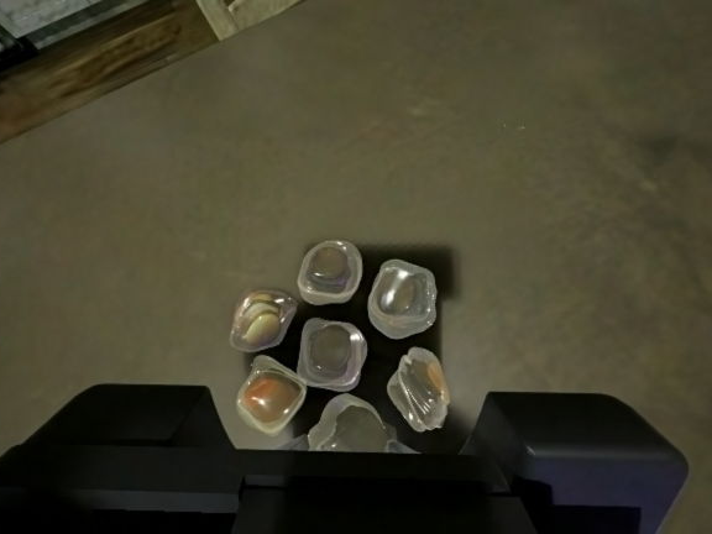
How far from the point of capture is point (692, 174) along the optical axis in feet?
0.756

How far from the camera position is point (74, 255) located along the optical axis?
237 millimetres

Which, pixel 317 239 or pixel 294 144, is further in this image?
pixel 294 144

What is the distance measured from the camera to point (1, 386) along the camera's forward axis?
0.688 feet

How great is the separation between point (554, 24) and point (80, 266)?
44.4cm

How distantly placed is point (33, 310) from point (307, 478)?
31.5 centimetres

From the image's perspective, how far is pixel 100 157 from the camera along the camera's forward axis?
0.264m

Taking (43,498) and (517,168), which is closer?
(43,498)

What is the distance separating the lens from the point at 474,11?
0.286 m

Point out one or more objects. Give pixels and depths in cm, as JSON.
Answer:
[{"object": "clear packet", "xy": [322, 344], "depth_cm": 17.9}]

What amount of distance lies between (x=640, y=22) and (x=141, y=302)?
46.0cm

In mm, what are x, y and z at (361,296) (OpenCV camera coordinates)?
(2, 20, 217)

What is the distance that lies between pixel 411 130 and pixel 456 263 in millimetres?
117

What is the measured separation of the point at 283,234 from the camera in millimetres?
233

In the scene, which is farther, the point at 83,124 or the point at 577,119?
the point at 83,124

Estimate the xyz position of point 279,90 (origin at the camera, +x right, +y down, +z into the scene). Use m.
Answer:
(-0.071, -0.159, 0.274)

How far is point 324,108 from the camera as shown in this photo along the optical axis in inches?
10.45

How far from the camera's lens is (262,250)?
0.230m
